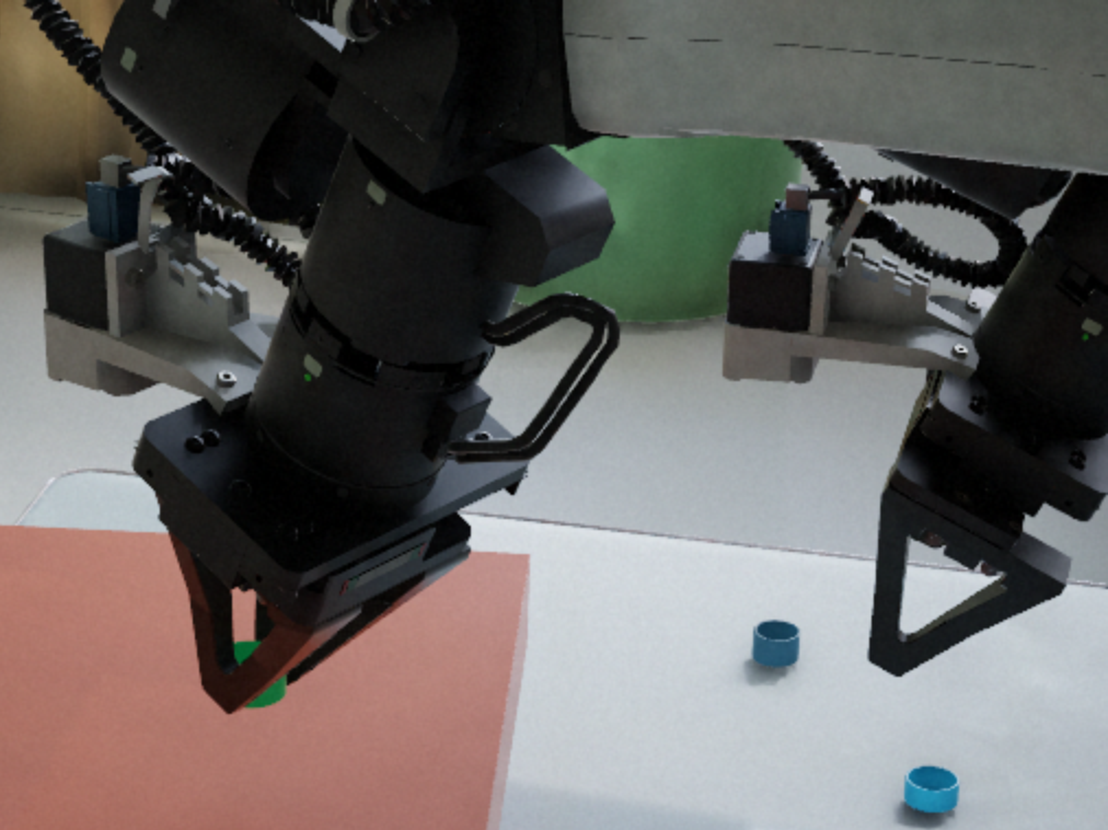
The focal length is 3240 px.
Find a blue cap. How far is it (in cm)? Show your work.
Position in the image: (936, 787)
Opposite edges: (904, 789), (958, 789)
Size in the image = 958 - 904 = 54 px
Real size: about 2.0 cm
Distance = focal length * real size / size in the image = 3240 * 2.0 / 54 = 120.0 cm
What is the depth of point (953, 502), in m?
1.07
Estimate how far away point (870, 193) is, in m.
1.10
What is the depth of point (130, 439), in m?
2.50
